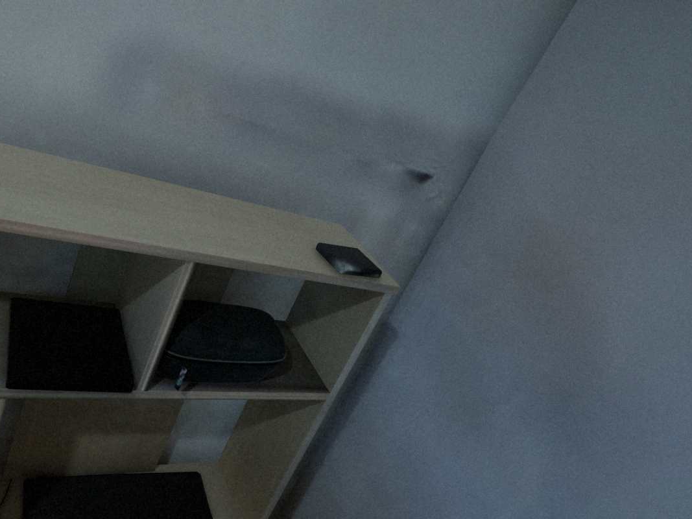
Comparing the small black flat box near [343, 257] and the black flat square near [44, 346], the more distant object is the small black flat box.
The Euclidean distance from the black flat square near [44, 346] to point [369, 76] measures 77.6 cm.
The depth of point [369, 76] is 110.6 cm.
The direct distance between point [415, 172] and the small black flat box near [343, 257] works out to 40.7 cm.
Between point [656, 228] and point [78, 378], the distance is 103.3 cm.
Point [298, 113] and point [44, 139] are 45.5 cm apart.
